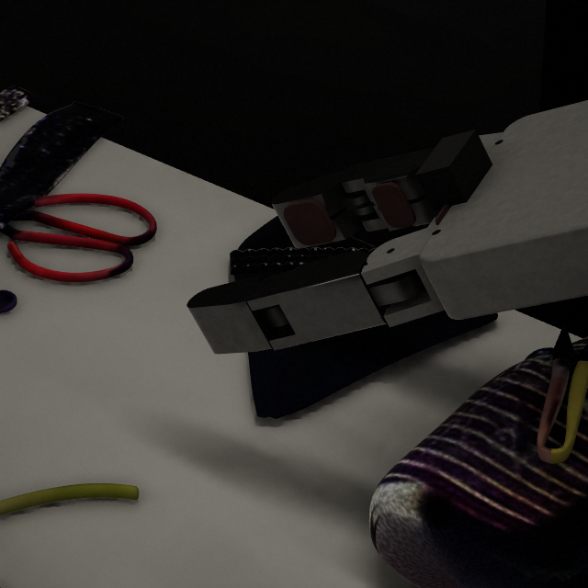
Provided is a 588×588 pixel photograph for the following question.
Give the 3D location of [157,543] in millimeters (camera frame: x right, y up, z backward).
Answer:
(-78, -142, -1154)

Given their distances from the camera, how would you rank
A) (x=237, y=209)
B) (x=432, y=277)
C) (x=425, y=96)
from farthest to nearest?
(x=425, y=96), (x=237, y=209), (x=432, y=277)

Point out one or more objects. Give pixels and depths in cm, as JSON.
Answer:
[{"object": "red handled scissors", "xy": [99, 241], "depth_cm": 138.0}, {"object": "dark curved strip", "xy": [60, 130], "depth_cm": 149.6}, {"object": "yellow handled pliers", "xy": [92, 492], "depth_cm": 118.0}, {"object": "speckled strip", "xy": [9, 107], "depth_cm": 152.6}]

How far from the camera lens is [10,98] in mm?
1535

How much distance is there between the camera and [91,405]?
4.111ft

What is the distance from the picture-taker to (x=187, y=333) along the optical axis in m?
1.309

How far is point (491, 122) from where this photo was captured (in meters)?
2.921

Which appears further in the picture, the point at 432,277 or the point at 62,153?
the point at 62,153

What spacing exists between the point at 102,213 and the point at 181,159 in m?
1.447

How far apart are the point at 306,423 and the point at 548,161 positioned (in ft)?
0.810

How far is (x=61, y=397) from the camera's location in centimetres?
126.0

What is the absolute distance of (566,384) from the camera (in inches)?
44.79

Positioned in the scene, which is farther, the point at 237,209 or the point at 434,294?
the point at 237,209

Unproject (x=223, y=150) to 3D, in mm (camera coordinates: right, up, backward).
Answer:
(-100, 204, -2877)

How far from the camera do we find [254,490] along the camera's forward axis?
1189mm

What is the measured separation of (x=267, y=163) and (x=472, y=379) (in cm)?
160.8

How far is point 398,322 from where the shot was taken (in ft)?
3.585

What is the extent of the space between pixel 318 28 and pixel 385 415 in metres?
1.972
